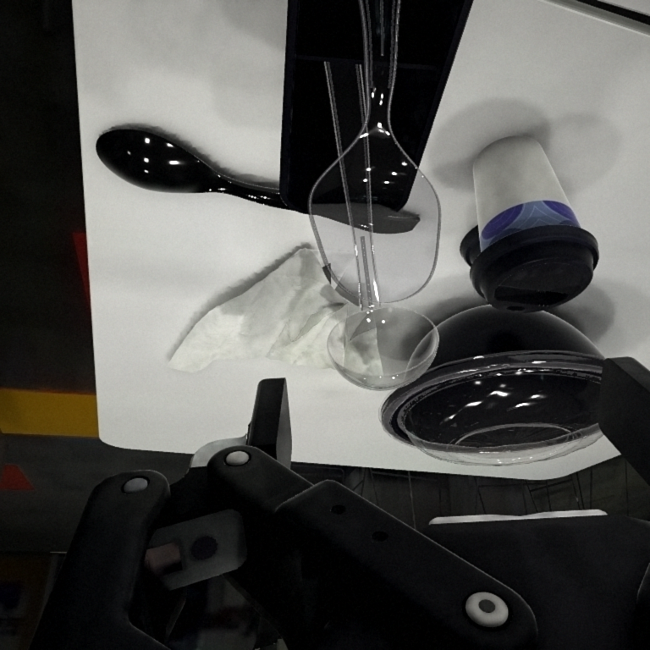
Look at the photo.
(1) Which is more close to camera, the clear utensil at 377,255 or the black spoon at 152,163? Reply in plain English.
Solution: The clear utensil is closer to the camera.
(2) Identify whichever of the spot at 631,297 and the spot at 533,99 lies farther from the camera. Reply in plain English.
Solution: The farther one is the spot at 631,297.
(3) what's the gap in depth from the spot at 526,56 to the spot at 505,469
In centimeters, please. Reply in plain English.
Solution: It's 80.7 centimeters farther away.
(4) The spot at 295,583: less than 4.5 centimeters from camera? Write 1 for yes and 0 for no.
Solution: 0
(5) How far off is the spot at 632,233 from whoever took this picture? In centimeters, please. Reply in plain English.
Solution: I'd say 49.6 centimeters.
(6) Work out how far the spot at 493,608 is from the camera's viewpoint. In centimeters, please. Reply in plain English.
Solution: Close to 7.1 centimeters.
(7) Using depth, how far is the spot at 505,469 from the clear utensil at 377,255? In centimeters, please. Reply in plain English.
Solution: They're about 102.2 centimeters apart.
